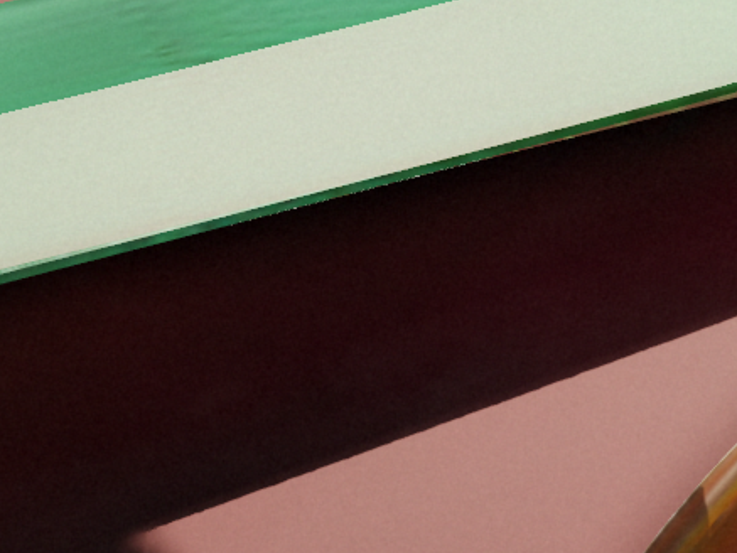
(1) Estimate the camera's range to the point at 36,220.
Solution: about 569 mm
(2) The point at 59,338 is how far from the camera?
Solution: about 574 mm
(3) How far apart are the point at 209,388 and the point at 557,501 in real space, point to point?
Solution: about 28 mm
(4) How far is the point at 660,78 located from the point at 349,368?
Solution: about 33 mm
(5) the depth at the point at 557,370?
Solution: about 570 mm
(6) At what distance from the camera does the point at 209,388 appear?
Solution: about 570 mm
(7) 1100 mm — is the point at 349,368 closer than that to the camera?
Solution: yes
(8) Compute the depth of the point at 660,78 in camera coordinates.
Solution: about 578 mm
